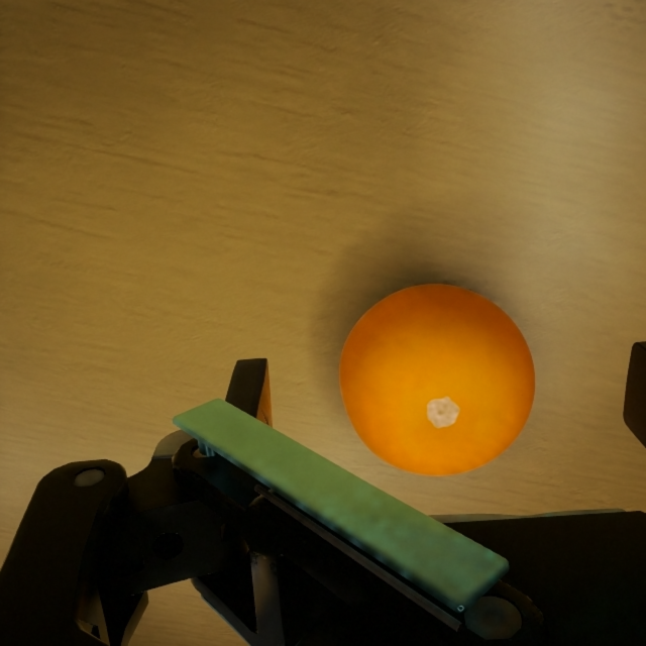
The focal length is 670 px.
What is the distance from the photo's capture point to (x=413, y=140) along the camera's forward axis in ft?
0.85

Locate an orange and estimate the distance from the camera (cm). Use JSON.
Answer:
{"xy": [429, 358], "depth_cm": 23.4}

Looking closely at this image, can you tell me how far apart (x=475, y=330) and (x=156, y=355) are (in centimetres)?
14.0

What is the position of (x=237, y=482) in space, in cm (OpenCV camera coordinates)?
(-1.3, 2.5, 10.3)

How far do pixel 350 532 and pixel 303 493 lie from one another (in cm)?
1.0

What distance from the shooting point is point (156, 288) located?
0.928ft

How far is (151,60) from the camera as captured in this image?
25.0 cm

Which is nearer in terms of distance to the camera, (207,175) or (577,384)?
(207,175)

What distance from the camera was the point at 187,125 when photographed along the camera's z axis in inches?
10.17

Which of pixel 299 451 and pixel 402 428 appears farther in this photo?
pixel 402 428

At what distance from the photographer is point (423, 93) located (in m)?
0.25

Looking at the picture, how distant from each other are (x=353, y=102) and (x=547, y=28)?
0.246ft

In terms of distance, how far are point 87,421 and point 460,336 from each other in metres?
0.18

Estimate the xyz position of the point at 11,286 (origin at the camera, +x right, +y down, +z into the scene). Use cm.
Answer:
(-13.1, -1.6, 28.3)

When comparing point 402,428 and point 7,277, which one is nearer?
point 402,428

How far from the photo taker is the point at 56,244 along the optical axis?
276mm

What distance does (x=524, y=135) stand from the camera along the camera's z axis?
25.9 cm

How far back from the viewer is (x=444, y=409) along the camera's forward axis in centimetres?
23.7
